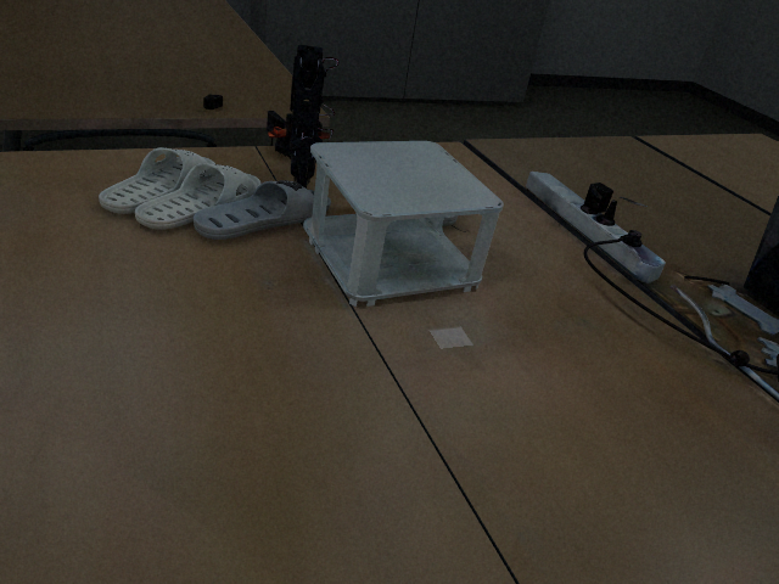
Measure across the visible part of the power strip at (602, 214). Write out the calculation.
Physical size ~ 9.2 cm
Endpoints: (584, 237), (615, 200)
Size in the image = sqrt((615 - 584)**2 + (237 - 200)**2) = 48 px
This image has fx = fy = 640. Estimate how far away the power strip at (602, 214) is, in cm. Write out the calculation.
Depth = focal length * physical size / size in the image = 640 * 9.2 / 48 = 122.7 cm
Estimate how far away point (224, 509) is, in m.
0.668
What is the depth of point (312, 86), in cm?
126.6
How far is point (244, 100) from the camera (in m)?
1.699
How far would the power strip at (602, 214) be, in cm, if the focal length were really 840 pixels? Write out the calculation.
Depth = focal length * physical size / size in the image = 840 * 9.2 / 48 = 161.0 cm
